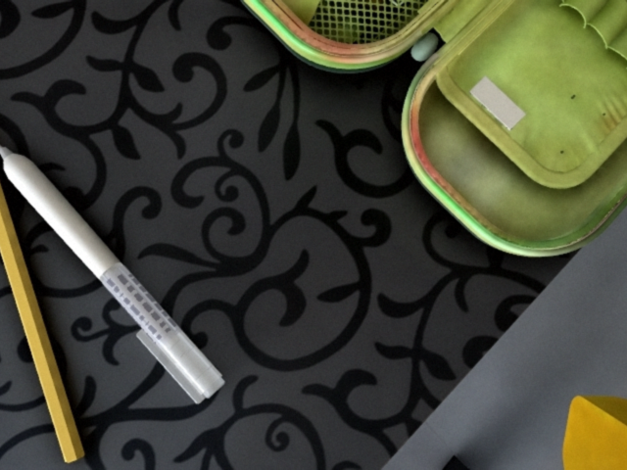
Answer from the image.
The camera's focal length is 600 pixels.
measured depth of the slim white cylinder @ 106,264 - 249 mm
the spot at pixel 293,89 depth estimate - 272 mm
more distant: the spot at pixel 458,265 or the spot at pixel 454,407 - The spot at pixel 454,407
the spot at pixel 277,359 z distance from camera - 256 mm
spatial distance the spot at pixel 351,18 to the spot at pixel 291,377 - 154 mm
dist the spot at pixel 626,418 to the slim white cylinder @ 106,264 - 213 mm
the spot at pixel 277,359 / the spot at pixel 293,89 distance - 121 mm
